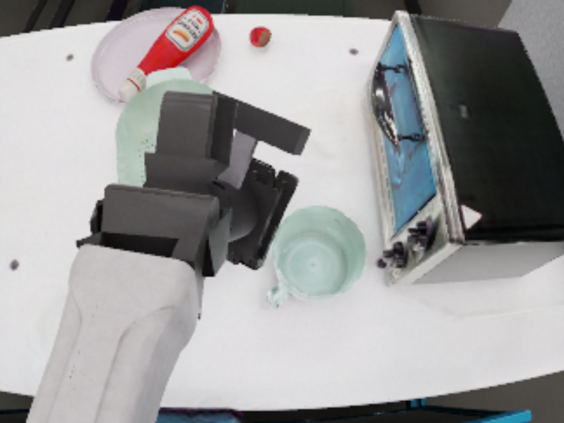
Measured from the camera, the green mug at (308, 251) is 25 in away.
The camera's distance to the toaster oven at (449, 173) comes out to 19 in.
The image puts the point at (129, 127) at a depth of 25 in.
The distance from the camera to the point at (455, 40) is 22 in.
